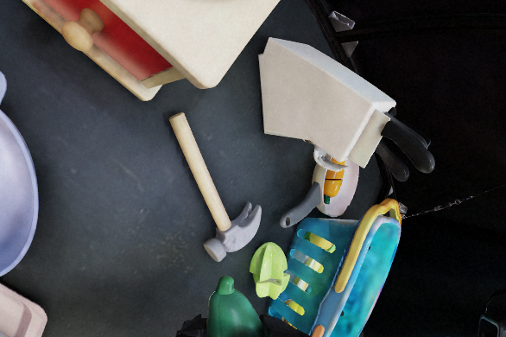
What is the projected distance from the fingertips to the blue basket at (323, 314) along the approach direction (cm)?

13.9

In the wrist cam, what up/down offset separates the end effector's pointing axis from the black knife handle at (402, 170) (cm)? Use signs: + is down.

-8.6

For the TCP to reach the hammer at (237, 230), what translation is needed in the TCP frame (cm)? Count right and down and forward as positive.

+0.4, -2.8, +13.9

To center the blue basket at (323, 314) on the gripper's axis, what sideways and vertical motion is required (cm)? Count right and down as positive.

+10.5, +8.0

